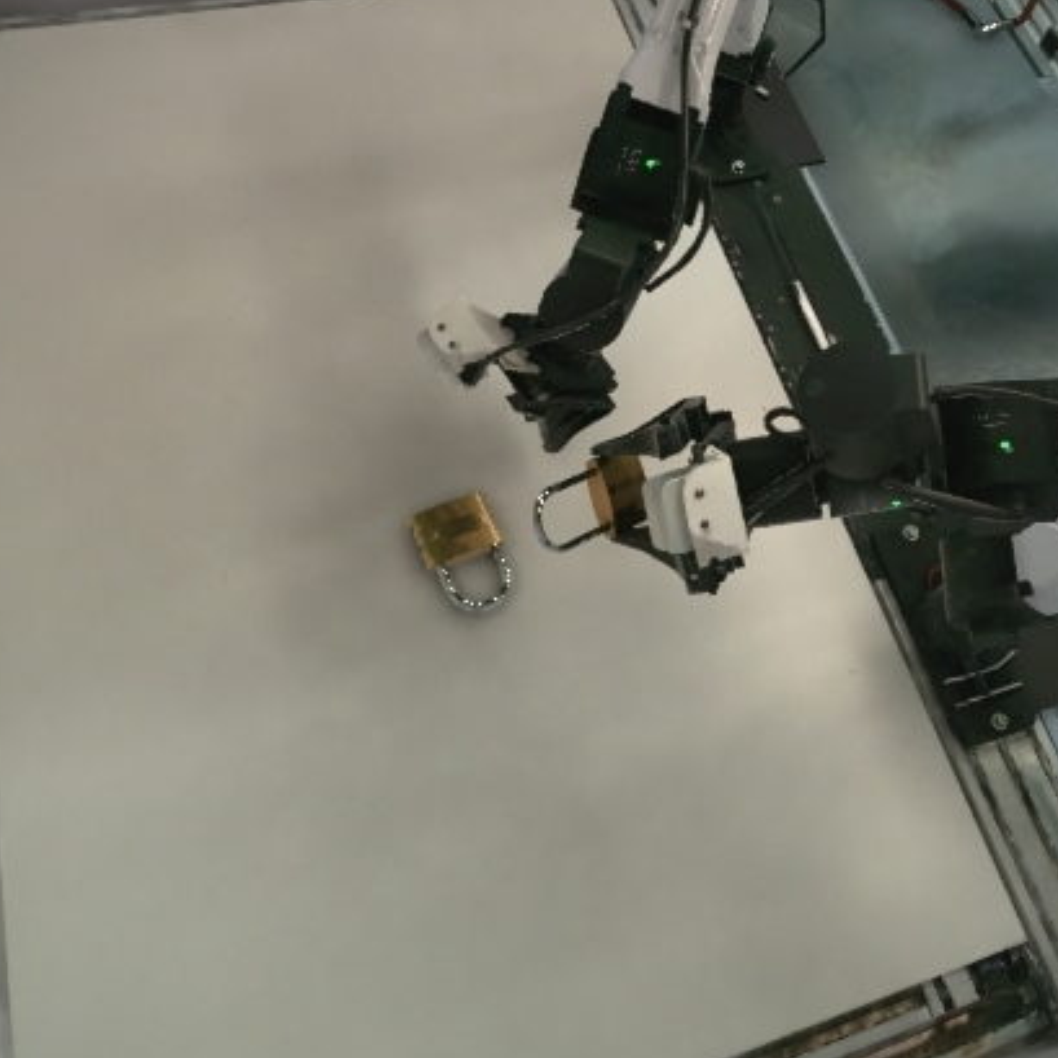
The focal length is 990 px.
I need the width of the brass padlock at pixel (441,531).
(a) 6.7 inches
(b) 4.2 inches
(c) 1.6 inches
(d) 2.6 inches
d
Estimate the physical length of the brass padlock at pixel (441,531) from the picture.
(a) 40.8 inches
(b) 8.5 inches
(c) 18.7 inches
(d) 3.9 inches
d
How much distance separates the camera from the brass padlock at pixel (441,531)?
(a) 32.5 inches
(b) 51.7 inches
a
